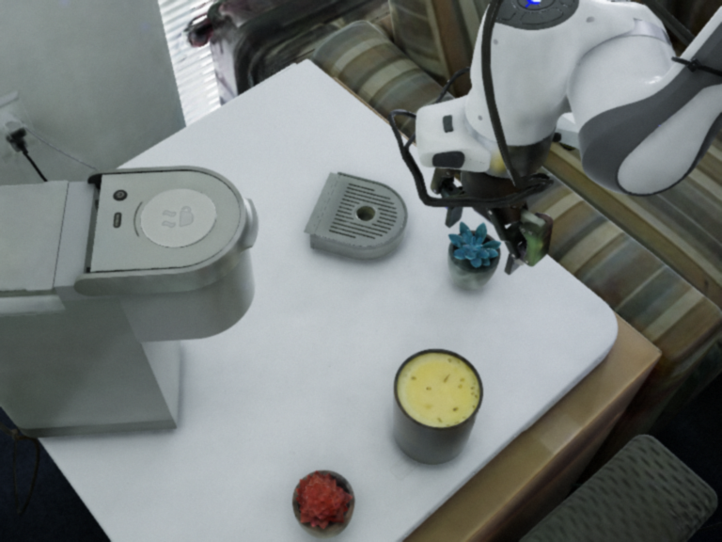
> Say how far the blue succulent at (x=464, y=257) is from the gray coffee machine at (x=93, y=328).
approximately 43.0 centimetres
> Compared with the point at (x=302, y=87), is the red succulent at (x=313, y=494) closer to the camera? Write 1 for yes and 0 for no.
1
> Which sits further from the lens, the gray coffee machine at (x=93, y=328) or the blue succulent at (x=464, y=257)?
the blue succulent
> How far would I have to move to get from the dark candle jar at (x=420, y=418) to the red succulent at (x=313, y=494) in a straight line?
approximately 12.7 centimetres
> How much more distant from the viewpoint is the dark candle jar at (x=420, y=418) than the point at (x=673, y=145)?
approximately 15.9 centimetres
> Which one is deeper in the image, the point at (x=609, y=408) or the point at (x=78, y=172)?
the point at (x=78, y=172)
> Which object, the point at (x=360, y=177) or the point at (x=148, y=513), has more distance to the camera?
the point at (x=360, y=177)
